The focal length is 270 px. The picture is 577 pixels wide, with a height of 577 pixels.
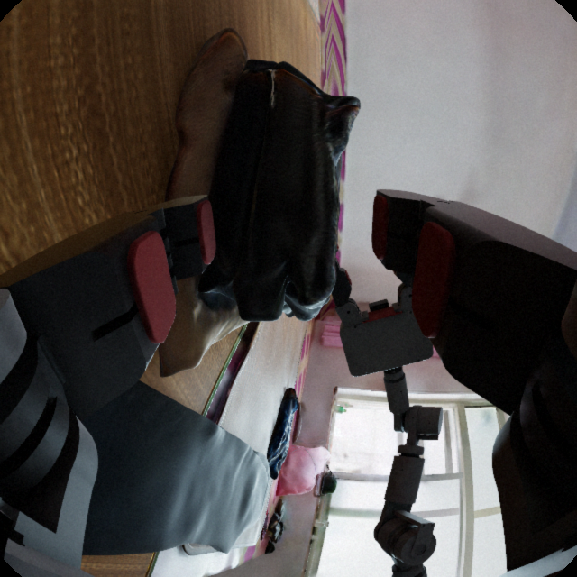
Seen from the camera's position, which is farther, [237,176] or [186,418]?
[186,418]

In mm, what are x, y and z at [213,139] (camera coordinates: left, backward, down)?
(57, -179, -113)

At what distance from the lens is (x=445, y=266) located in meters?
0.063

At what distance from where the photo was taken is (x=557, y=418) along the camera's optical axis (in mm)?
24

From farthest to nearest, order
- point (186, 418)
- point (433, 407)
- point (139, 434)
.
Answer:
1. point (433, 407)
2. point (186, 418)
3. point (139, 434)

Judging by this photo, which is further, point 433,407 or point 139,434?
point 433,407

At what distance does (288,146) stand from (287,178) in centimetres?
2.7

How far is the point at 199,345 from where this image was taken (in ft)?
0.690

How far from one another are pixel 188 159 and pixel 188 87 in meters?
0.079

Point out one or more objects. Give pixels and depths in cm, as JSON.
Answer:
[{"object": "dark folded garment", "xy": [229, 187], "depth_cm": 19.1}, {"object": "blue patterned garment", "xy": [277, 460], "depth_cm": 82.7}]

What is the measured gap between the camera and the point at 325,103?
0.595 ft

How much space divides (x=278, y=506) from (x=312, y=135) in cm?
155.4

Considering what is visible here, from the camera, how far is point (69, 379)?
50 mm

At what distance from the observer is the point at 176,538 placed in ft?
0.639

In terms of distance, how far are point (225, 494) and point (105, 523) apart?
1.138ft

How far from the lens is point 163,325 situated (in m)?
0.082

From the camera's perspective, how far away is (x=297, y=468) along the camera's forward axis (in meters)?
1.129

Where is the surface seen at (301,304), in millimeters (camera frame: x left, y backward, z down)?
(-9, -177, 10)
